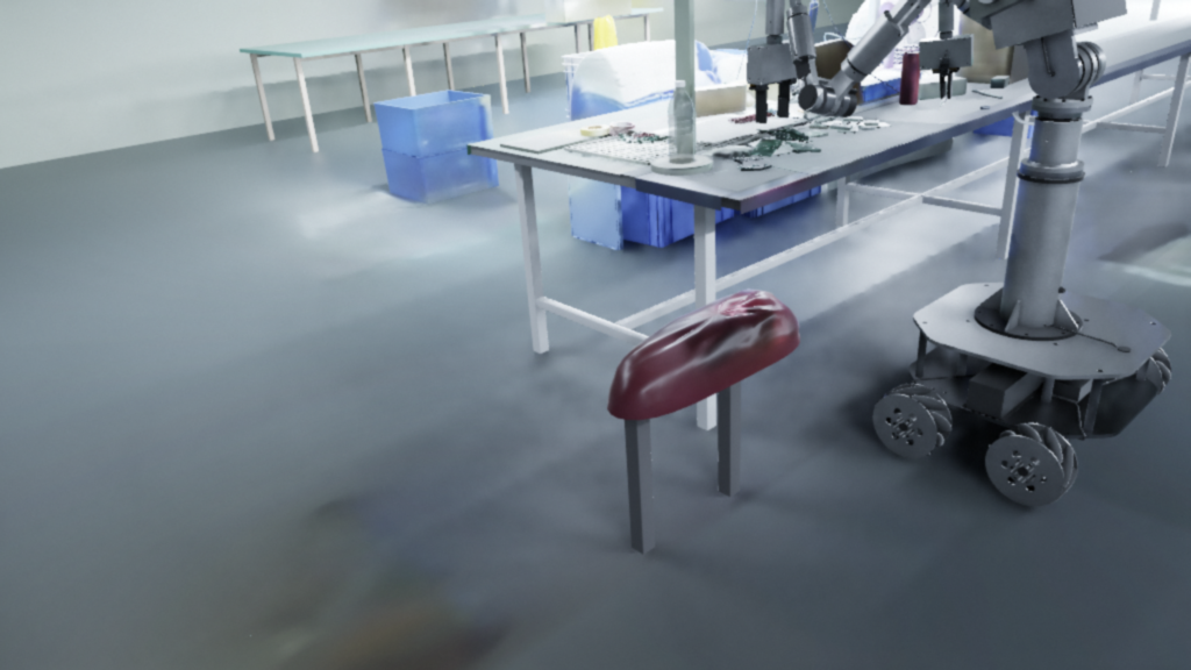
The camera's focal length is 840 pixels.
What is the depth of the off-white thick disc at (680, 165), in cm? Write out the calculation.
Physical span: about 15.6 cm
Endpoints: (650, 166), (713, 164)
Span in the image = sqrt((713 - 650)^2 + (166 - 164)^2) = 63 px
Depth = focal length * physical span / span in the image = 840 * 15.6 / 63 = 208.0 cm
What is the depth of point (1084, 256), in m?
3.40
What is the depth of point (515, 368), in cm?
279.6
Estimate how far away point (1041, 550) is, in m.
1.81
